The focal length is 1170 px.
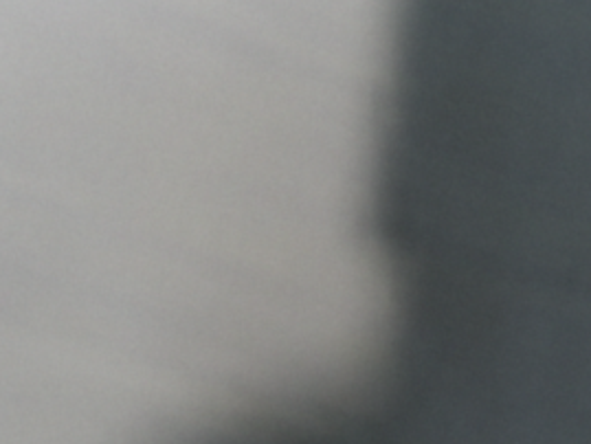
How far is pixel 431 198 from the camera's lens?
0.104 meters

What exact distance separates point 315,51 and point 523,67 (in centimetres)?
1.8

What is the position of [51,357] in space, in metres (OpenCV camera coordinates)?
(-0.023, 0.013, 0.110)

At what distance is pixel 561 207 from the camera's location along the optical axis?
10.5 cm

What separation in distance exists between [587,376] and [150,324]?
41mm

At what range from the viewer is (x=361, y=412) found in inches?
4.40

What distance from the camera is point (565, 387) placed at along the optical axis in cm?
11.1

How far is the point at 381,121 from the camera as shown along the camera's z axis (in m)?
0.102

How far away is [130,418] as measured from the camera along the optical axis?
0.368 ft

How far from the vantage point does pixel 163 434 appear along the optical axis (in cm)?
11.3

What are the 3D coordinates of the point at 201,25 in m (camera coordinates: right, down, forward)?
(-0.008, -0.016, 0.099)

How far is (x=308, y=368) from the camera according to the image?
4.34 inches

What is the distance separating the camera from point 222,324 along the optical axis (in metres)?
0.109

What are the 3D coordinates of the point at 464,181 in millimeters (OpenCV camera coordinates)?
(15, -3, 104)
